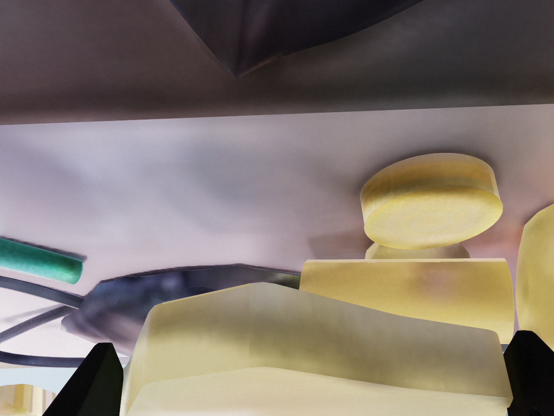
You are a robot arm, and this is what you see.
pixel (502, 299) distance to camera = 225 millimeters.
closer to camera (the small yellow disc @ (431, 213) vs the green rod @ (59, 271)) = The small yellow disc.
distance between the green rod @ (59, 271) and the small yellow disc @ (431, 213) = 181 millimeters.
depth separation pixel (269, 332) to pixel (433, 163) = 117 millimeters.
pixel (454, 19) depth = 111 millimeters.
